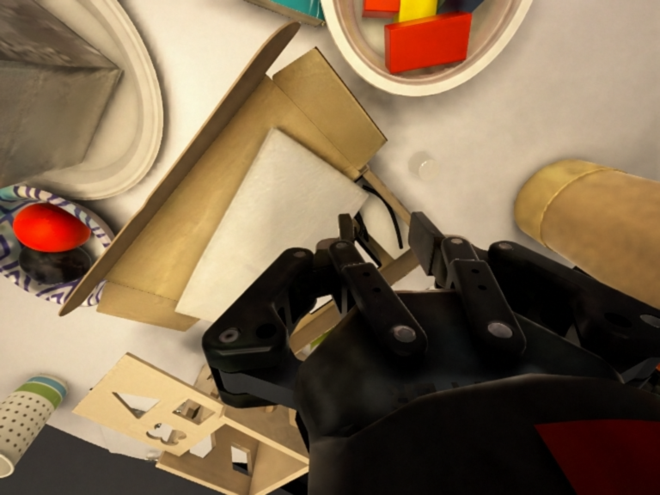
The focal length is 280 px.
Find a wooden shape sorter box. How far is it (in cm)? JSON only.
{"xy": [244, 427], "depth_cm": 30.1}
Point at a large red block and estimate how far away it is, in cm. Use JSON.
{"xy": [412, 50], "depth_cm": 21.8}
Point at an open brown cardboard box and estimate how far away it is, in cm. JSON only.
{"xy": [335, 133], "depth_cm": 23.7}
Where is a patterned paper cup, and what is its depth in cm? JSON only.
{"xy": [45, 396], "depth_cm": 44.7}
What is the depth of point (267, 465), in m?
0.392
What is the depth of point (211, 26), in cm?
25.6
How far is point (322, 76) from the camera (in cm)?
20.0
